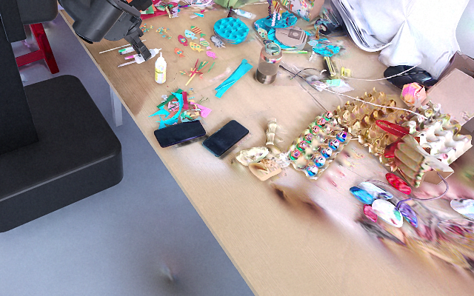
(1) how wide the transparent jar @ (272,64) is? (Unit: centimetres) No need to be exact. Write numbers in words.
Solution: Eight centimetres.
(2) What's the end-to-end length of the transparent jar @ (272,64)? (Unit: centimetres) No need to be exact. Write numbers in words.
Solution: Sixteen centimetres.
